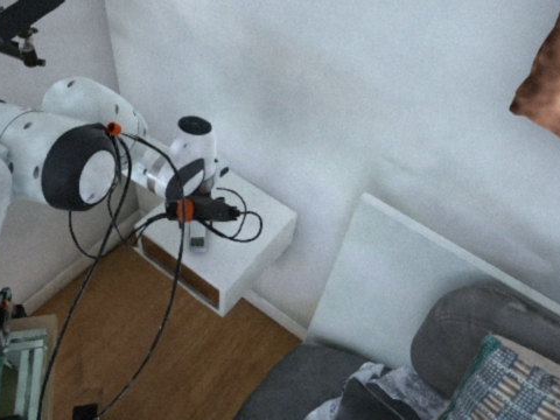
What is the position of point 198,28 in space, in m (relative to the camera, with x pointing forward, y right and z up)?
(1.168, -0.189, 0.423)

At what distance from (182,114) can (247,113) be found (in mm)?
267

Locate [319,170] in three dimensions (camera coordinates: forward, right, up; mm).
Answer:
(1218, 96, 96)

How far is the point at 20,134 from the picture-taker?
1.916 feet

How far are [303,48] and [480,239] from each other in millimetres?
540

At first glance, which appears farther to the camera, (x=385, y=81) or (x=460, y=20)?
(x=385, y=81)

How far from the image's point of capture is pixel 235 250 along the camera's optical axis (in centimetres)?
128.3

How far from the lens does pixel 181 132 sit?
0.991 meters

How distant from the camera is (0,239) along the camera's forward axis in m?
1.478

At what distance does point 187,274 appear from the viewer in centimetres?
130.9

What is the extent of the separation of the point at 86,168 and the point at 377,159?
66.1 cm

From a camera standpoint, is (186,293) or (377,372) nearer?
(377,372)

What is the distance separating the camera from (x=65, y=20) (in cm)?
125.6

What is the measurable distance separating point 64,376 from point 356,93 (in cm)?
133.7

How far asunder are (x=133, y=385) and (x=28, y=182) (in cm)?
125.8

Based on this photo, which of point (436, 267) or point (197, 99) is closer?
point (436, 267)

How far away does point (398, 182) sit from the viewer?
1.083 meters

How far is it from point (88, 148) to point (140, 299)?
1365 millimetres

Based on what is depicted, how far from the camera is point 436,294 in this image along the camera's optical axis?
39.59 inches

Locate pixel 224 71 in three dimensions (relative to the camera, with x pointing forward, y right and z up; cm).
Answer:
(120.6, -13.3, 33.3)

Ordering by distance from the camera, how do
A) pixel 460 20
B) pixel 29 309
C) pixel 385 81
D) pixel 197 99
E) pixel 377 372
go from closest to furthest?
pixel 460 20, pixel 385 81, pixel 377 372, pixel 197 99, pixel 29 309

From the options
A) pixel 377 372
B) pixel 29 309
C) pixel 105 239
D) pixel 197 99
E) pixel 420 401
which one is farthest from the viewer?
pixel 29 309

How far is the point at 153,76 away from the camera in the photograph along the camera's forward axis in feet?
4.582
